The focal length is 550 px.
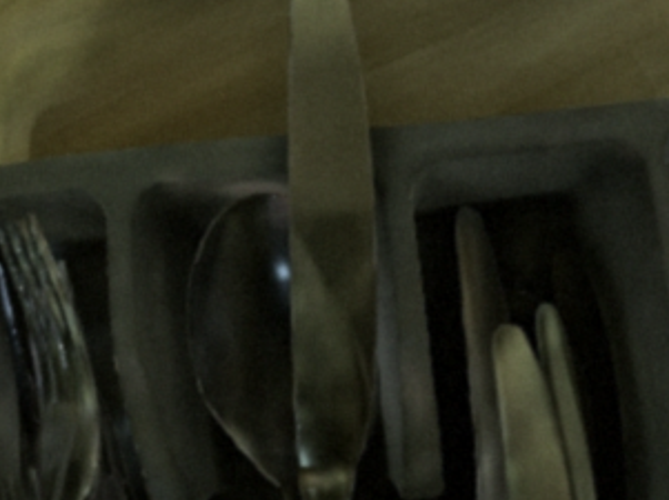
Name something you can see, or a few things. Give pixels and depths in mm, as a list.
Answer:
- table knife (316, 161): 111 mm

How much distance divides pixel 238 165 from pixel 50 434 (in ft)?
0.305

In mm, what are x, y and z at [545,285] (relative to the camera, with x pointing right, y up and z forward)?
(62, -12, 155)

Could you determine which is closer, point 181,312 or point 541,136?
point 541,136

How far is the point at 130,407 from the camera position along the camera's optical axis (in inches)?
4.61

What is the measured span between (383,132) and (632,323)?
8.2 centimetres

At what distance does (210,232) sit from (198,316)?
0.068ft

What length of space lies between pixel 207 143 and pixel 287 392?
0.064 metres

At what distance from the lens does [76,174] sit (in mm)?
118

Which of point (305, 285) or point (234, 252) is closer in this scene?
point (305, 285)

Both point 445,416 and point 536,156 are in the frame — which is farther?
point 445,416

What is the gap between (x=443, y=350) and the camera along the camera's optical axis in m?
0.154

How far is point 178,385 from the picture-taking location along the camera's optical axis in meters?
0.132

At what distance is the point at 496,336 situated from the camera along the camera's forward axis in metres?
0.134

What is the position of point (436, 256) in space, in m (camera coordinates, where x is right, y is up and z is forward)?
(0.029, -0.002, 0.157)

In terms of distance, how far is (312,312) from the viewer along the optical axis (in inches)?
4.42

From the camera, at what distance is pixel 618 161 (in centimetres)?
12.4

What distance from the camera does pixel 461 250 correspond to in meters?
0.136
